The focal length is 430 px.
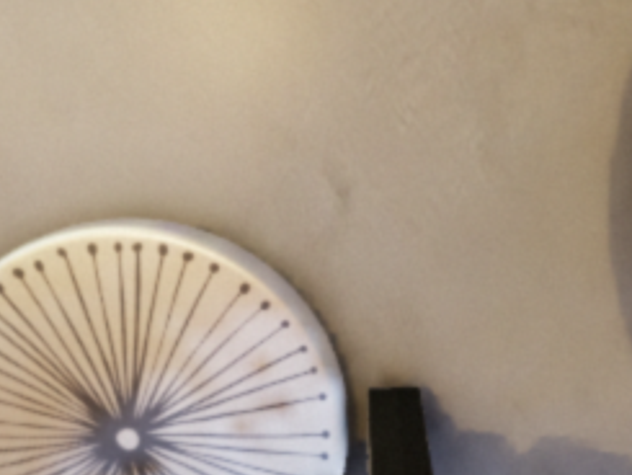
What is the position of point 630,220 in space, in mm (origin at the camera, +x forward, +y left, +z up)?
(99, -78, 6)

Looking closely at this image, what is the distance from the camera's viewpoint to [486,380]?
115 mm

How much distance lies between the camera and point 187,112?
0.338ft

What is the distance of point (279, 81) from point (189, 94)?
22 millimetres

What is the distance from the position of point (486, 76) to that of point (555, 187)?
32 millimetres

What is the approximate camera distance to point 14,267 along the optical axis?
109 millimetres

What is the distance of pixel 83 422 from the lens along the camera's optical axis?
119mm

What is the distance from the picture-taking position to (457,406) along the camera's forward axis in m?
0.117

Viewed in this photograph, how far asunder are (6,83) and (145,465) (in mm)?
97

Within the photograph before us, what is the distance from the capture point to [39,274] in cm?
10.9

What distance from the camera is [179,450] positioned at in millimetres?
118

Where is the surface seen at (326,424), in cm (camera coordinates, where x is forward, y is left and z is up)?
(11.3, -0.4, -4.1)

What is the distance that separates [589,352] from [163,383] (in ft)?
0.343

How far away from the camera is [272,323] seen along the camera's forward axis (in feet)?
0.350

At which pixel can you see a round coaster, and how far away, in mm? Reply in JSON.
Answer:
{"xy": [58, 398], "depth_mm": 118}
